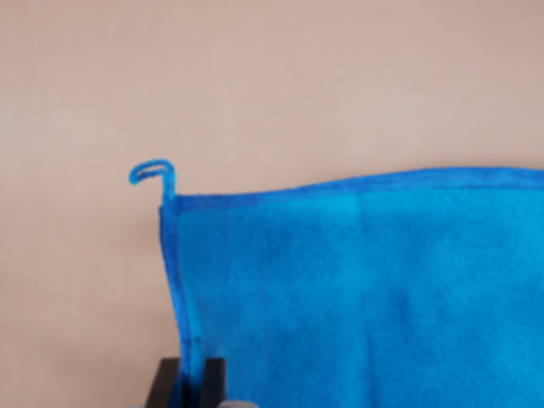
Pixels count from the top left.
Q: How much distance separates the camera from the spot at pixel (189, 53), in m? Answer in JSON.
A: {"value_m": 0.296}
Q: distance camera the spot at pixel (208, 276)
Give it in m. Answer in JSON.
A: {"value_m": 0.169}
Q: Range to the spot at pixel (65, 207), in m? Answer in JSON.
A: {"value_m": 0.345}
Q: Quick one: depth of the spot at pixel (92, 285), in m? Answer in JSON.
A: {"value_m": 0.340}
